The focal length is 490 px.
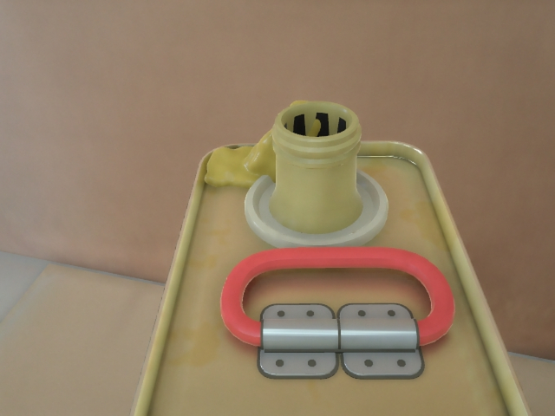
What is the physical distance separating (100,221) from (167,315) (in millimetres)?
348

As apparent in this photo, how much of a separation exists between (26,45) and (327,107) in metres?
0.291

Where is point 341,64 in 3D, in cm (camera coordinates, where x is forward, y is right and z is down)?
(29.7, 3.9, -8.7)

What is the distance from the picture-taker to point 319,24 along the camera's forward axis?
0.938ft

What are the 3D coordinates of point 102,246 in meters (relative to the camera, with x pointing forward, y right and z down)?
(0.476, -0.171, 0.038)

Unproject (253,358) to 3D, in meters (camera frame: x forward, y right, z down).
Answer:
(0.124, -0.006, 0.038)

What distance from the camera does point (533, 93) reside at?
0.276 metres

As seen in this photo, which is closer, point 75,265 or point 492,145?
point 492,145

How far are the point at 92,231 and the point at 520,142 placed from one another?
372 mm

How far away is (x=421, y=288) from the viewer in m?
0.140

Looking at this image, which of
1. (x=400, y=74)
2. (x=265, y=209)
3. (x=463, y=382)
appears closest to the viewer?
(x=463, y=382)

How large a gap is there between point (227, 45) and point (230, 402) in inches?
9.72

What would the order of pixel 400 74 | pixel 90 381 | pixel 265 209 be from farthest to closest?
pixel 90 381 → pixel 400 74 → pixel 265 209

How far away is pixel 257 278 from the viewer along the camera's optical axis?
145mm

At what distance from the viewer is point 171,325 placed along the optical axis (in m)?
0.134

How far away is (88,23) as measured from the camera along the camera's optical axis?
328 millimetres

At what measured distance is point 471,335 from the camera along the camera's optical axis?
0.127 meters

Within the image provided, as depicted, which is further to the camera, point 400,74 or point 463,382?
point 400,74

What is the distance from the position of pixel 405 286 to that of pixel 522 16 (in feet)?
0.623

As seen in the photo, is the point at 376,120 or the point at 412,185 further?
the point at 376,120

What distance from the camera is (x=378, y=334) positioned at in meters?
0.122

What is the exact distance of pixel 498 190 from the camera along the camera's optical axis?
1.048 feet

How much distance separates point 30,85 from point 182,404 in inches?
13.42
